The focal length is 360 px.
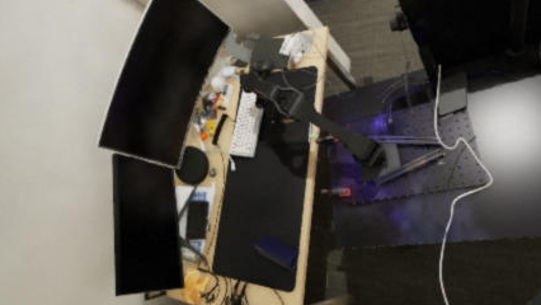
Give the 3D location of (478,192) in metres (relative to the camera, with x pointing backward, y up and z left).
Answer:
(-1.087, -0.121, -0.633)

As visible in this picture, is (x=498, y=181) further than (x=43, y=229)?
No

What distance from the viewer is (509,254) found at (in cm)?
160.0

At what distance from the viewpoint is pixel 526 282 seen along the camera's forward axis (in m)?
1.548

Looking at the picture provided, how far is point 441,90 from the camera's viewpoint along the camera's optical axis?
3.874 ft

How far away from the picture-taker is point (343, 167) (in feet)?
4.365

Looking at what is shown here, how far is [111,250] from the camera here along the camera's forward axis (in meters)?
1.607

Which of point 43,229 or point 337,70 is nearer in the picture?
point 43,229

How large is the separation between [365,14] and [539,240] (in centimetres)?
157.0

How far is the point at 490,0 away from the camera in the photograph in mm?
901

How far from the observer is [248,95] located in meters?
1.589

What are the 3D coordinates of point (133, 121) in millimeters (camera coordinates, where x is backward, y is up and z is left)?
(-1422, 126, 548)

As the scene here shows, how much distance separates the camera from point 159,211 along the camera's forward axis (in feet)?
4.800

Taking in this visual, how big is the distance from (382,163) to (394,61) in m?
1.110

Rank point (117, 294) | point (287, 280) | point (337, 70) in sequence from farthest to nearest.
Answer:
point (337, 70) > point (287, 280) > point (117, 294)

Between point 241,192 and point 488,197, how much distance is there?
90.3 cm

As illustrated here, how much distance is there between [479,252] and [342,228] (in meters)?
0.825
